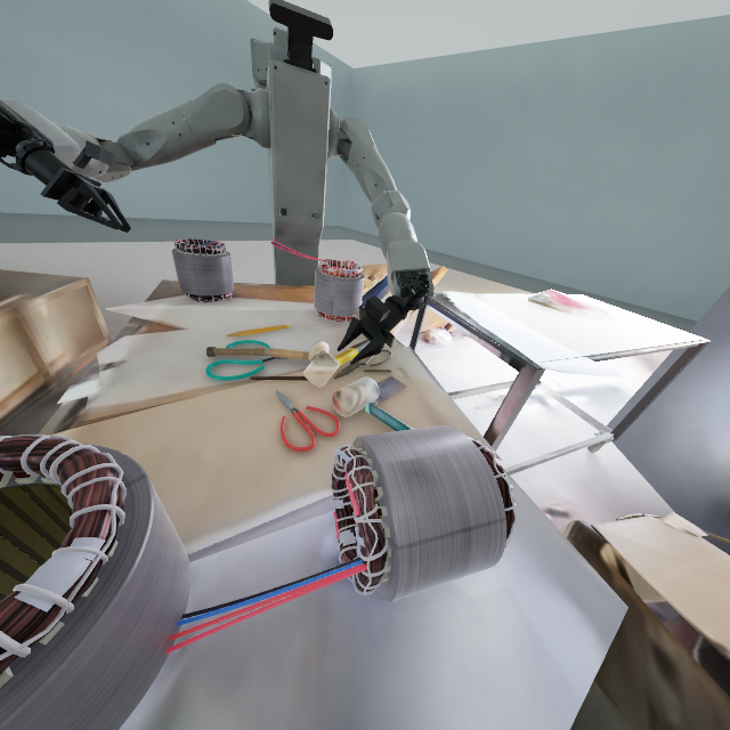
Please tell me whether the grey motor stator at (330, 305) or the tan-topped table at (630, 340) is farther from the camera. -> The tan-topped table
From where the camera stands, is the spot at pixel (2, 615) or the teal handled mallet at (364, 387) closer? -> The spot at pixel (2, 615)
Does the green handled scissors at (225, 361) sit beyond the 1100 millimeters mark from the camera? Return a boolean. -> False
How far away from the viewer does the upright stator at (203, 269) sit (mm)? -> 730 millimeters
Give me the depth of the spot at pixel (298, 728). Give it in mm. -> 199 millimeters
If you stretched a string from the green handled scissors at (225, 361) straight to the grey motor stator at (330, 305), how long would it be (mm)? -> 328 millimeters
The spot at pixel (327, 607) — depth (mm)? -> 259 millimeters
